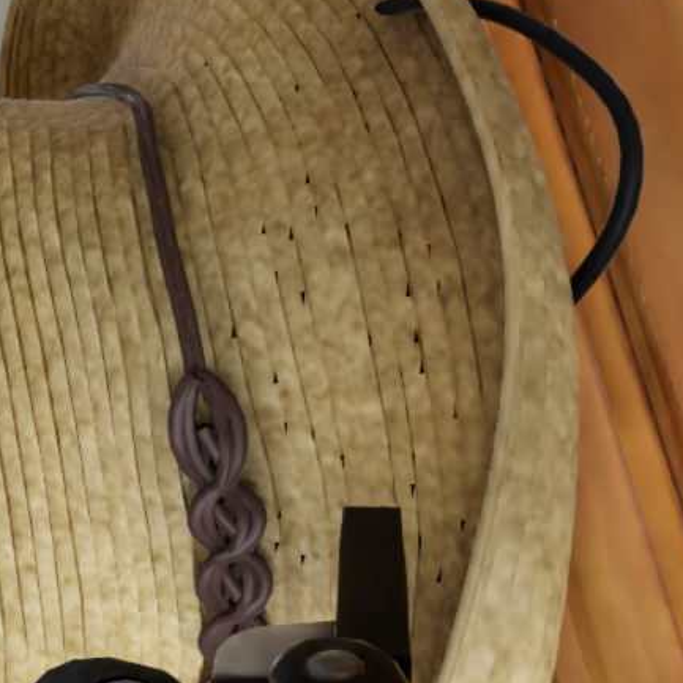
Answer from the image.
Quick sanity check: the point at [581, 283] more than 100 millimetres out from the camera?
yes
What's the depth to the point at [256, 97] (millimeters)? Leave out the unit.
259
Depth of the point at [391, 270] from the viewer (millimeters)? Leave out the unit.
238
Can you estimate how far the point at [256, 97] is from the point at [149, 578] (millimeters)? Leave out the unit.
92
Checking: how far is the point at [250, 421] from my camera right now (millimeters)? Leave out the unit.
243
